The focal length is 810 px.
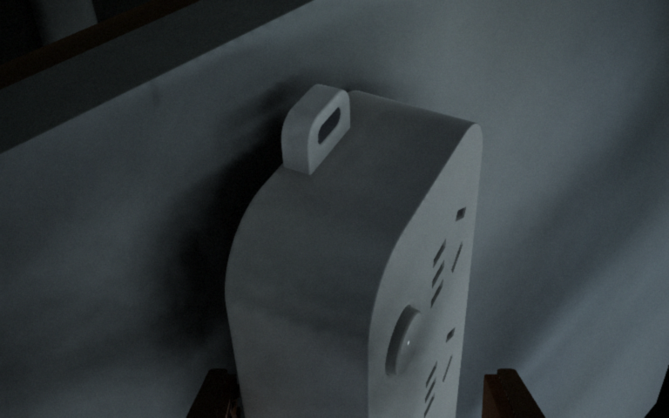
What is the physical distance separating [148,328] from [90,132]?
5.4 centimetres

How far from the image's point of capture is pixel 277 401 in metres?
0.171

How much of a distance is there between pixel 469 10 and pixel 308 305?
0.349 ft

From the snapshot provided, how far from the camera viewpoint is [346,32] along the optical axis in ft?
0.601

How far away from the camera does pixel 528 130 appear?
0.277 meters

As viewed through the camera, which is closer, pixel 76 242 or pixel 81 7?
pixel 76 242

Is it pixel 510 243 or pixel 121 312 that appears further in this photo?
pixel 510 243

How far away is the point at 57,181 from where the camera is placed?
0.144 metres

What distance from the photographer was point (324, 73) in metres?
0.184

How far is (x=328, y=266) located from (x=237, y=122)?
42 millimetres

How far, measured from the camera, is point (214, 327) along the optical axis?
0.197 metres

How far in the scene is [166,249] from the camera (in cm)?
17.2

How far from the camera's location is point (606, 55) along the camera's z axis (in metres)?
0.297

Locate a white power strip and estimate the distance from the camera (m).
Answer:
[361,258], 0.146 m

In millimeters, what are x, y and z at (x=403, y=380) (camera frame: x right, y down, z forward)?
(15, 38, 179)

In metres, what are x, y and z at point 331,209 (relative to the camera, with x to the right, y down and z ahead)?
(-0.001, 0.000, 0.153)

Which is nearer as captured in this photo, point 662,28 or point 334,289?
point 334,289

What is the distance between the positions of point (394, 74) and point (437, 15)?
19 mm
